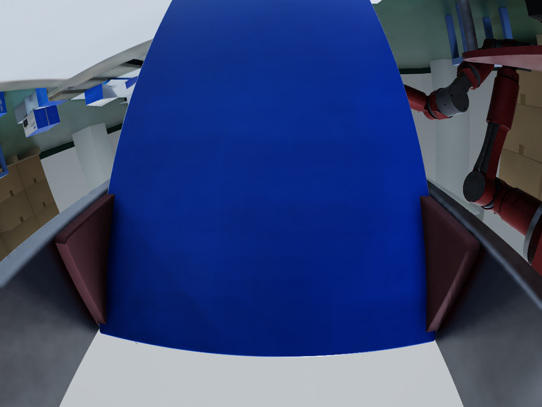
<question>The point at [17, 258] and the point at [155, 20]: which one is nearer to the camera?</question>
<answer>the point at [17, 258]</answer>
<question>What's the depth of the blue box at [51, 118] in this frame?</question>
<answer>approx. 919 millimetres</answer>
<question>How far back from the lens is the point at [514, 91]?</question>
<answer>approx. 396 millimetres</answer>
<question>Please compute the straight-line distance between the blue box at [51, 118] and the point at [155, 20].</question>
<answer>approx. 886 millimetres</answer>
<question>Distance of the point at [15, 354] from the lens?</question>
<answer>approx. 21 millimetres</answer>
